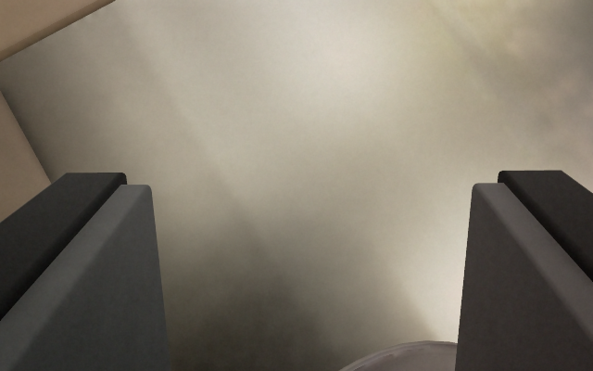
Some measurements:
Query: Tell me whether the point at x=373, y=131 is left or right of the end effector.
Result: right
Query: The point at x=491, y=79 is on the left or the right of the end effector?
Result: right
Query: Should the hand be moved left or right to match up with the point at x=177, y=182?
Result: left
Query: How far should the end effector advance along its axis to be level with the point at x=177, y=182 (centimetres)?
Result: around 21.4 cm
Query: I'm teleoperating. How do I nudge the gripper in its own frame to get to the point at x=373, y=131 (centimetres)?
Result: right: 3.1 cm, down: 4.0 cm and forward: 22.1 cm
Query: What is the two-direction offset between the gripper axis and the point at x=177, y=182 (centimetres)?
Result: left: 6.6 cm and down: 6.5 cm
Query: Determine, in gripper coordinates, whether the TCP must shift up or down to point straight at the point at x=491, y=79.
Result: down
